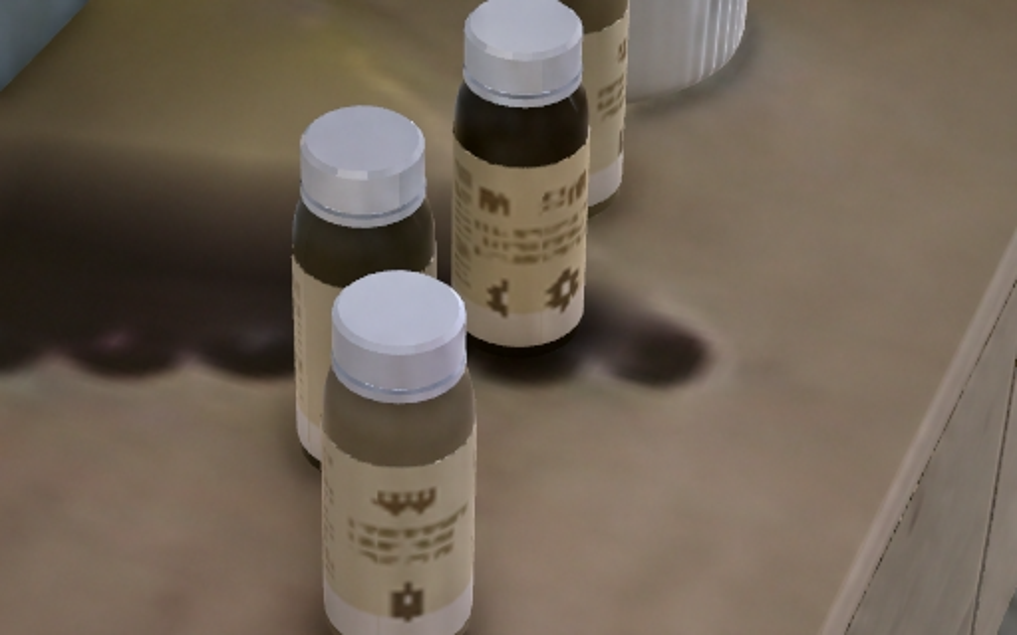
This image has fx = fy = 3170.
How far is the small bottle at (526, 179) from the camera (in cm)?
89.2
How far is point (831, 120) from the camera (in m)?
1.024
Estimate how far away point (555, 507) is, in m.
0.873
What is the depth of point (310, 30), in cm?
105.9
